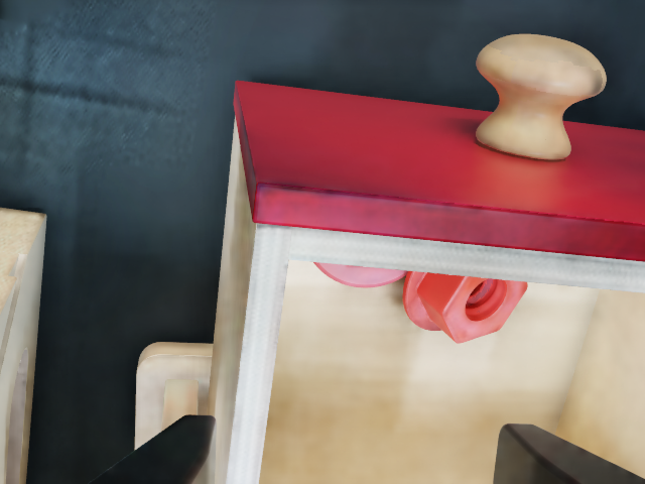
Compute the norm of the vector from the spot at <400, 376> to the spot at <230, 11>. Use mm. Say it as you would aloud. one hundred eleven millimetres
Compute the norm of the vector from the spot at <463, 264> to the spot at <191, 434>. Use mm. Say it as you would aloud. fifty-three millimetres
Compute the norm of the vector from the spot at <216, 391> to the spot at <535, 310>. Use mm. Say it as you would aloud. ninety-seven millimetres
What depth does the camera see the spot at <400, 376> at, in mm? Say it as you would aloud. two hundred thirty-five millimetres
Say the depth of the spot at <191, 434>. Use mm. Say it as you would aloud. ninety-four millimetres
Which is closest to the camera between the spot at <81, 271> and the spot at <463, 264>? the spot at <463, 264>
